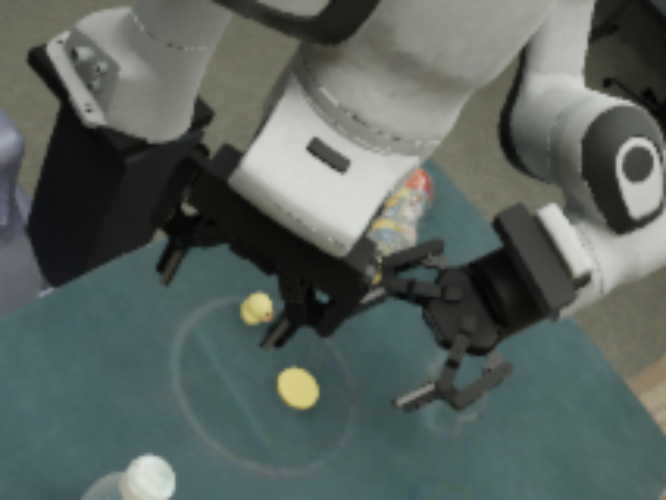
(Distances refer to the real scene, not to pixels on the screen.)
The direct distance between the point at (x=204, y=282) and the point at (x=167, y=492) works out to 43 centimeters.
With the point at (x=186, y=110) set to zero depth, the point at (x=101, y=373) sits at -21 centimeters.
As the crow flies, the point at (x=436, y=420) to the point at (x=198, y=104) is 52 centimeters.
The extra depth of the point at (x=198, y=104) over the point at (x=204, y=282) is 15 centimeters.
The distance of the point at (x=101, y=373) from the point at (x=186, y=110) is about 36 centimeters.
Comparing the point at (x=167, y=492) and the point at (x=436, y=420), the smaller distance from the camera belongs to the point at (x=167, y=492).
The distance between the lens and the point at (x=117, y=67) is 86 centimeters.
